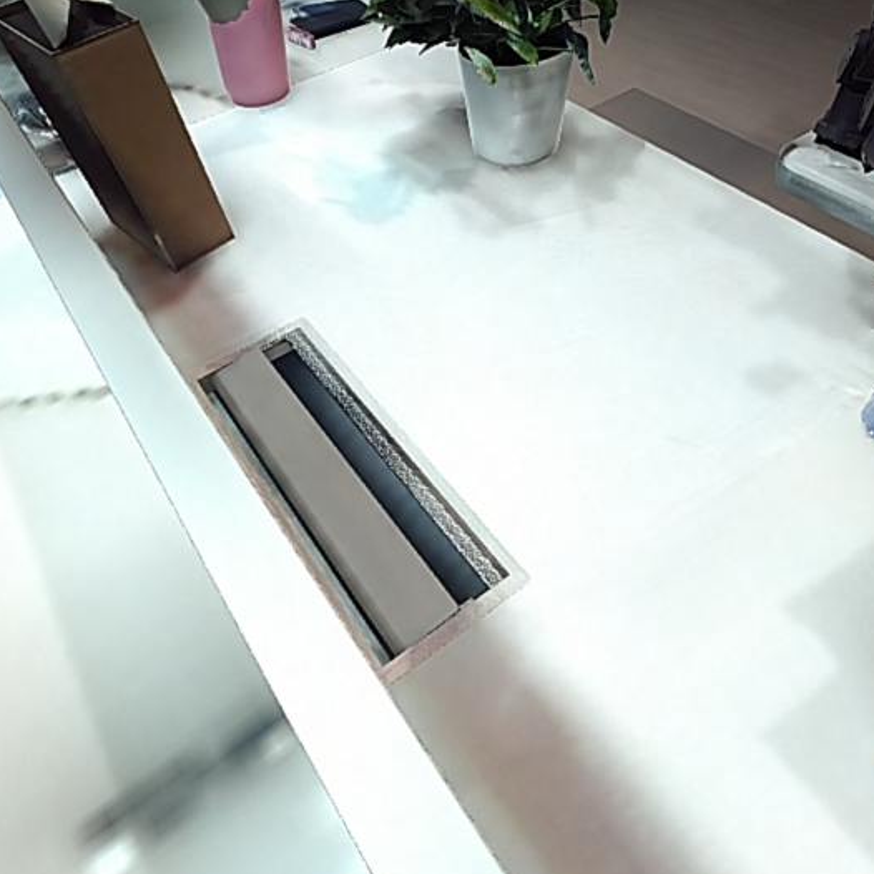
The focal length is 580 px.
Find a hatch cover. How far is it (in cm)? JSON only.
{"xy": [250, 386], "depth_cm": 60.7}
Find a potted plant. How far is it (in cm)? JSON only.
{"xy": [507, 60], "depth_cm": 71.3}
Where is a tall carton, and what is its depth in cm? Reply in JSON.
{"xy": [105, 135], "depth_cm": 58.2}
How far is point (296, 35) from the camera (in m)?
1.032
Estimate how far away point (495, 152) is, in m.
0.775
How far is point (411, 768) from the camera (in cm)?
9.8
